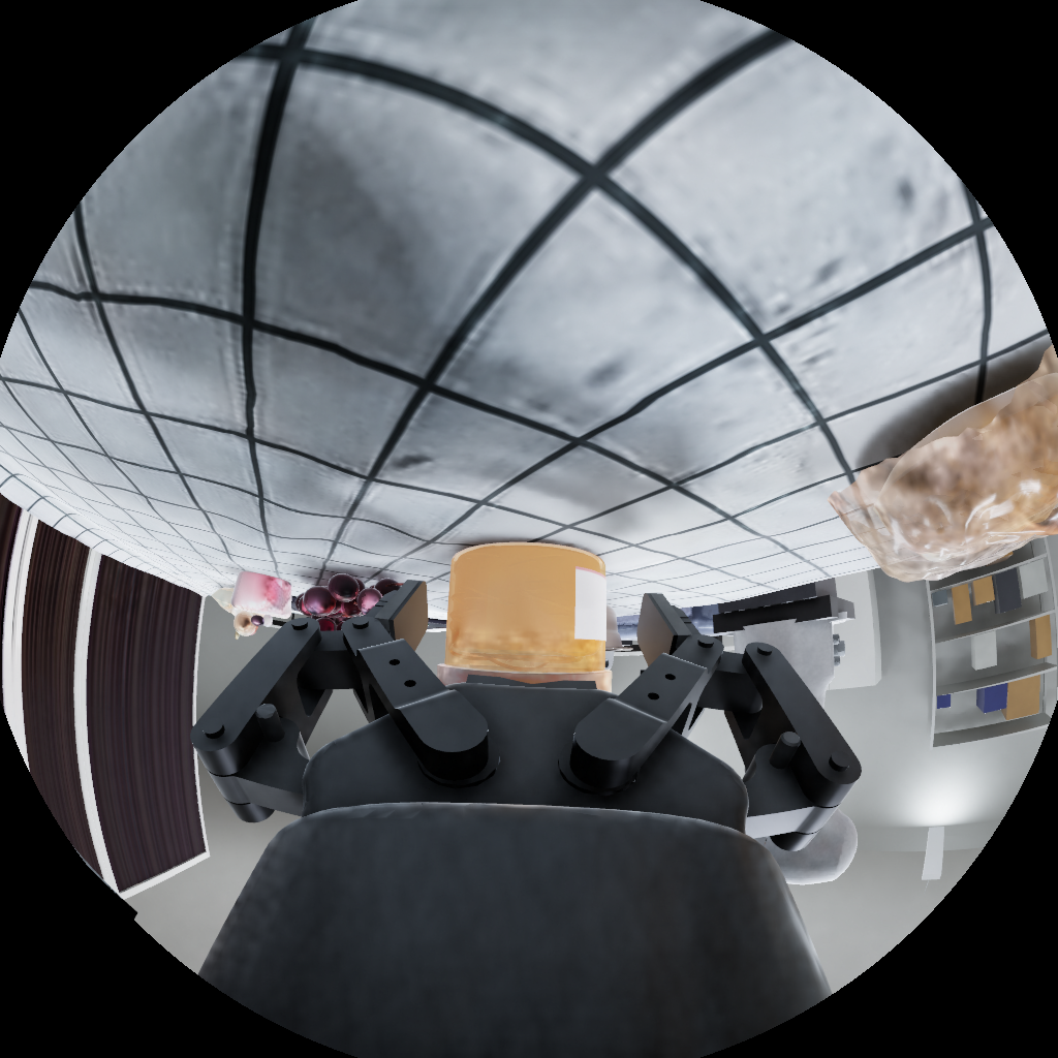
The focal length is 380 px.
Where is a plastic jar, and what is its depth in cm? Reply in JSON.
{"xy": [550, 615], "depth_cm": 15.2}
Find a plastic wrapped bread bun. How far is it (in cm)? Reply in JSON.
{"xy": [942, 524], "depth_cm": 5.1}
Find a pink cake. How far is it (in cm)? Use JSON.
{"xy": [268, 592], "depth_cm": 29.8}
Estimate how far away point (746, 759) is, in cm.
7.8
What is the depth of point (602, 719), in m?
0.061
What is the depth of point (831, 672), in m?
0.349
